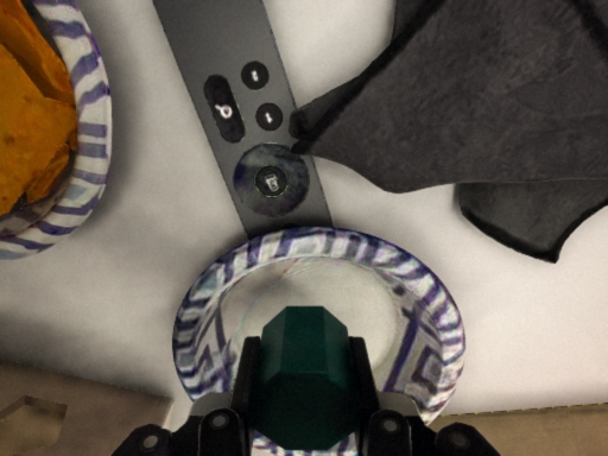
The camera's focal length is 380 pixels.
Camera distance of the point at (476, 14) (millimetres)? ~138 mm
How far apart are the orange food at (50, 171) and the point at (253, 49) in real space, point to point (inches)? ~4.3 in
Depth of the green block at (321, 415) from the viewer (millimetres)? ~133 mm
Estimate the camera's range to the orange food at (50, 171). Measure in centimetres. ~17.5 cm
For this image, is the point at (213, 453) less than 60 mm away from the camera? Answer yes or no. No
